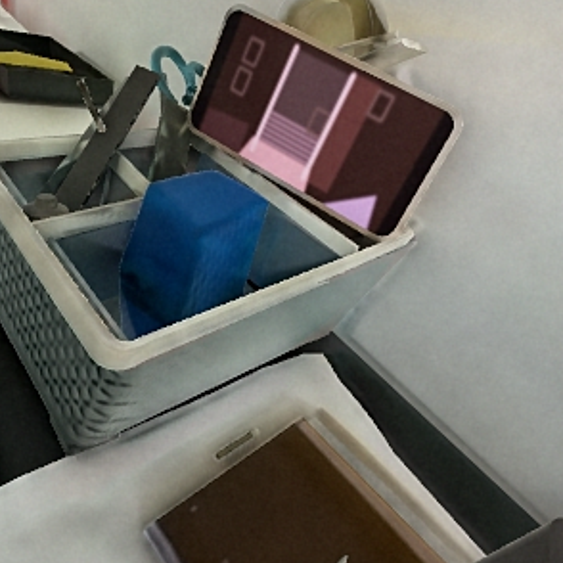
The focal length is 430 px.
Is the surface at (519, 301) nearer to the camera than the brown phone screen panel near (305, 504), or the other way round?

the brown phone screen panel near (305, 504)

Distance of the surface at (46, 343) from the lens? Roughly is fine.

20 cm

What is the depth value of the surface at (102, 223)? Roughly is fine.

22 cm

